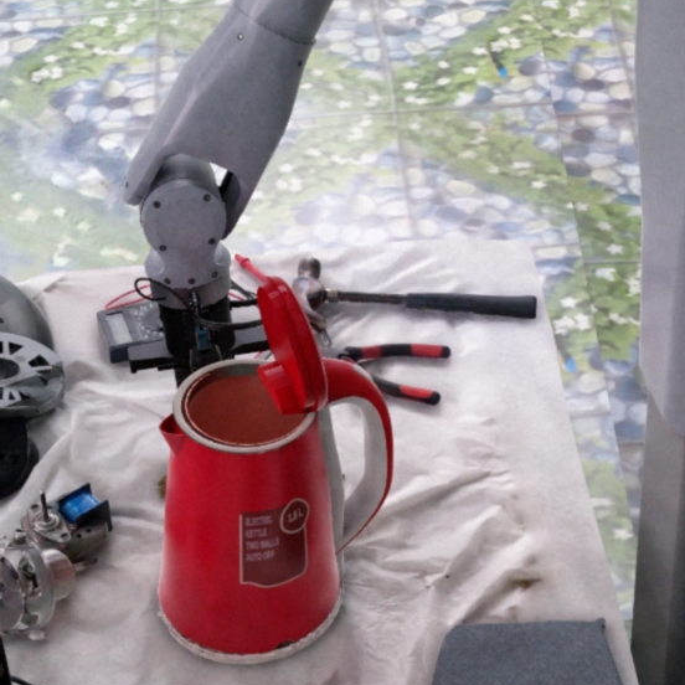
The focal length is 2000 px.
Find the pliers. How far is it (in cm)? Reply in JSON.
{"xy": [425, 350], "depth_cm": 208.7}
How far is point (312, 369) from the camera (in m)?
1.63
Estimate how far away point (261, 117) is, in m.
1.79
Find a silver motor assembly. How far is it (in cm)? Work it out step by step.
Position in the image: (25, 587)
Endpoints: (13, 635), (49, 548)
Span in the image = √((49 - 13)² + (635 - 548)²) = 94 px
Actual span ≈ 8.5 cm
Depth = focal length × actual span / span in the image = 2000 × 8.5 / 94 = 180.9 cm
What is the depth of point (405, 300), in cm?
215.5
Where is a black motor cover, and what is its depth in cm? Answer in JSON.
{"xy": [14, 428], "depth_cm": 198.9}
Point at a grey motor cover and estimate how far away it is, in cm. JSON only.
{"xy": [44, 393], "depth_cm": 202.8}
